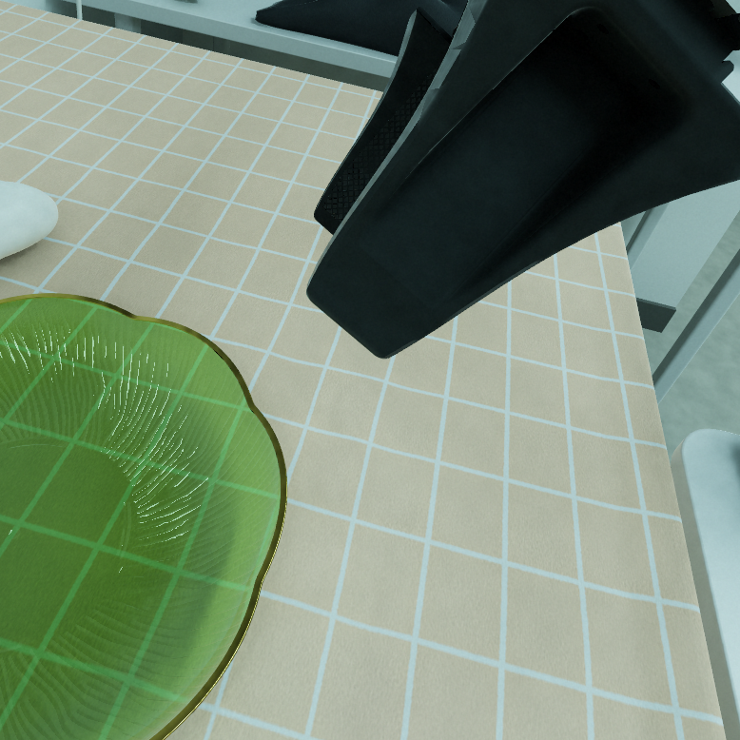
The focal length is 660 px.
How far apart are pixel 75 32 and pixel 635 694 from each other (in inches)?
30.62

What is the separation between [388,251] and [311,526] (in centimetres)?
25.6

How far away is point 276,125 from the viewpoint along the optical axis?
0.618m

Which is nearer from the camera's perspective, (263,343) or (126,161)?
(263,343)

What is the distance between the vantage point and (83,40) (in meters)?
0.672

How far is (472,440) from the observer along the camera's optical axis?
405 mm

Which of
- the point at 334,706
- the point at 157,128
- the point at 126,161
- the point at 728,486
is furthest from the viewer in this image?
the point at 157,128

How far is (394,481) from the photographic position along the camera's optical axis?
14.83 inches

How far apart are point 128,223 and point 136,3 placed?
0.565 m

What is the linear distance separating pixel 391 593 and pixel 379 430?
0.095 metres

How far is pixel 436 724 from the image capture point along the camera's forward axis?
303 millimetres

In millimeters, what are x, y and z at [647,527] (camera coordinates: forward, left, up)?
(386, -153, -84)

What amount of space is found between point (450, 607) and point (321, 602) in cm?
6.2

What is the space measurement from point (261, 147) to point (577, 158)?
1.711ft

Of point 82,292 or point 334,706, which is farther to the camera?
point 82,292

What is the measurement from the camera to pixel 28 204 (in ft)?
1.348

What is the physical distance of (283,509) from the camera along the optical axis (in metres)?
0.309

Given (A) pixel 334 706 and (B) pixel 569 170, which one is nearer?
(B) pixel 569 170

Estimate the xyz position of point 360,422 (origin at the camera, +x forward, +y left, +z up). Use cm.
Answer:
(39.9, 0.6, -2.9)

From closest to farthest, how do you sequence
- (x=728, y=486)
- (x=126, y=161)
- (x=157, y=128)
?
1. (x=728, y=486)
2. (x=126, y=161)
3. (x=157, y=128)

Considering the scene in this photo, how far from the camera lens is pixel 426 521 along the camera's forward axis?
14.35 inches

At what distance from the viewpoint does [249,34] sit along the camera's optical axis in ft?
2.799

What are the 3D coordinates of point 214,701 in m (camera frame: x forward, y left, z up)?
(0.292, 0.065, -0.135)
